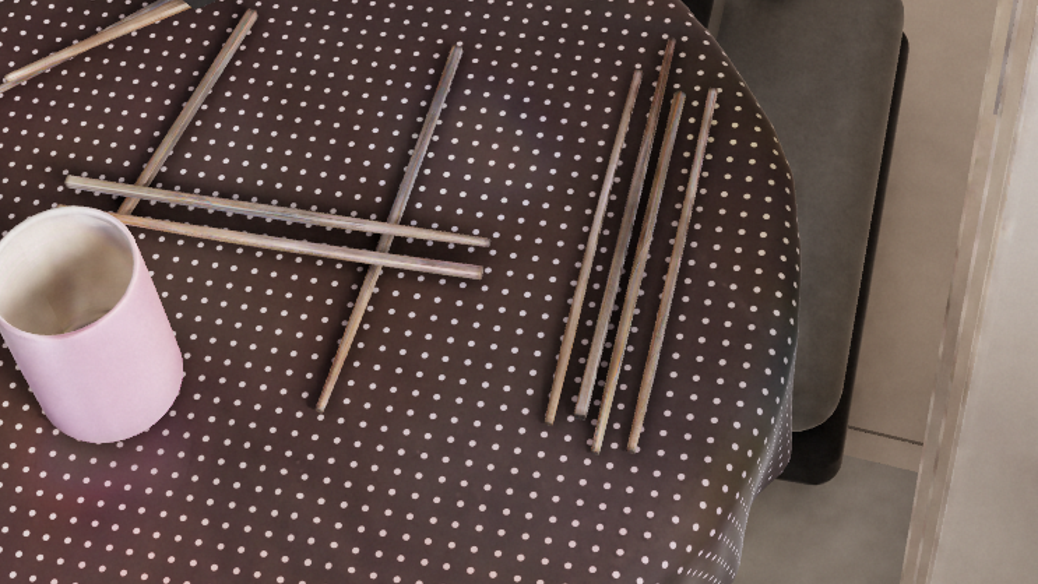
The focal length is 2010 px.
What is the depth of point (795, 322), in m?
1.082
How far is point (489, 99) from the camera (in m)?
1.186
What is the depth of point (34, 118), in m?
1.235
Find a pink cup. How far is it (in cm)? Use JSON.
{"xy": [113, 316], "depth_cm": 101.3}
